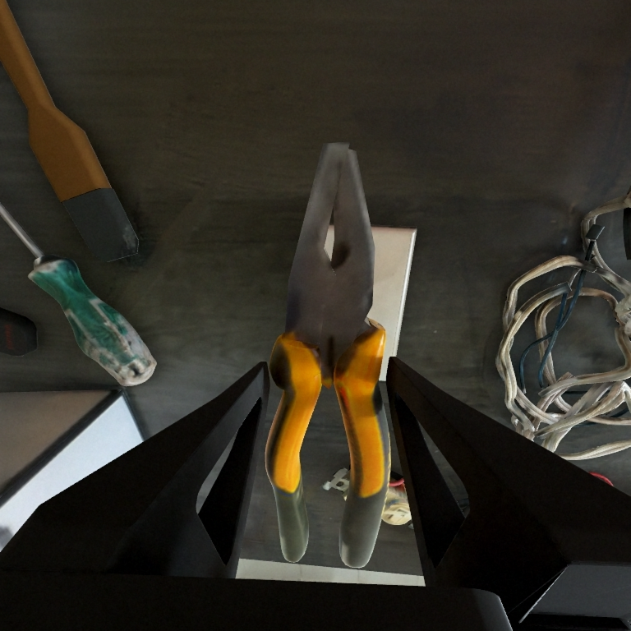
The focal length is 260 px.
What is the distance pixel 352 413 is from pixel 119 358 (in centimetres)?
19.0

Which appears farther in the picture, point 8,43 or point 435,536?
point 8,43

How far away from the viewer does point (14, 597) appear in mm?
33

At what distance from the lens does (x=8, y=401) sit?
0.238 m

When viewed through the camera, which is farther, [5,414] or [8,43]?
[5,414]

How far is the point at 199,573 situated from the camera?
0.190 ft

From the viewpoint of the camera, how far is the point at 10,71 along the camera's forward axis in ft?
0.517

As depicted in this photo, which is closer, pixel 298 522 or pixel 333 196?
pixel 333 196

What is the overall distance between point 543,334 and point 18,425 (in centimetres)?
41.5

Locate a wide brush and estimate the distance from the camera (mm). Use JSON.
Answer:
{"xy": [96, 197], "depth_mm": 177}

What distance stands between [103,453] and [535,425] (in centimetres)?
35.6

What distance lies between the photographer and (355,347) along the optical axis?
99 mm

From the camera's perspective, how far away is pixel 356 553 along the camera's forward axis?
0.140m

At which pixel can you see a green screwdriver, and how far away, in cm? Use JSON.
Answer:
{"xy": [99, 335], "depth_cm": 19.5}

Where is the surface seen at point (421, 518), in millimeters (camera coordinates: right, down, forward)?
(32, 61, 78)

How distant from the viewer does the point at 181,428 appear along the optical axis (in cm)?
6.3

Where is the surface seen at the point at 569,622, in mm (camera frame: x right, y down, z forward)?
(41, 49, 42)

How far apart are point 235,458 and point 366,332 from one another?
65mm

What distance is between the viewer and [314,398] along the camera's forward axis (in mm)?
107

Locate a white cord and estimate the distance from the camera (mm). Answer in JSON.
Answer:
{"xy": [545, 401], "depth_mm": 207}
